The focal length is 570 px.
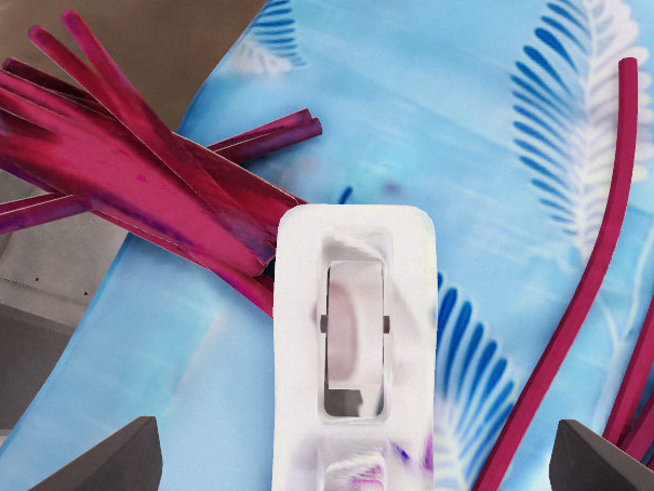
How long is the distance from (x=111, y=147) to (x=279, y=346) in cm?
10.1

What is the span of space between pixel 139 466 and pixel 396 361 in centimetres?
9.0

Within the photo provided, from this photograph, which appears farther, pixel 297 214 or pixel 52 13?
pixel 52 13

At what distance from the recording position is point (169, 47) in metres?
1.108

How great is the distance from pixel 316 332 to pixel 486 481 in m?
0.079

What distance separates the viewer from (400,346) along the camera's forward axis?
6.82 inches

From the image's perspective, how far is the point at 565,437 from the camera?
0.336 feet

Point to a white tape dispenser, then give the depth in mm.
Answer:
(384,371), 202 mm

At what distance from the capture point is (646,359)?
0.650 ft

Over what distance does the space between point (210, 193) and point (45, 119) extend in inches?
2.91

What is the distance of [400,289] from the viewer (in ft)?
0.565

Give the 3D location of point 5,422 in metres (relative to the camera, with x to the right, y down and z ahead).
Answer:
(-0.315, 0.174, 0.576)

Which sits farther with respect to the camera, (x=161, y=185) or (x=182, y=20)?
(x=182, y=20)

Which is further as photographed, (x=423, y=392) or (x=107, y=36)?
(x=107, y=36)

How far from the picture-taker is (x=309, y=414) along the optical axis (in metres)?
0.179

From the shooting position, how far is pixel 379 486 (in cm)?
14.7

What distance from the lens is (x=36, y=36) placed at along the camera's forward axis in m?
0.225

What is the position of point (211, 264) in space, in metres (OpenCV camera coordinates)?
(-0.042, 0.007, 0.209)
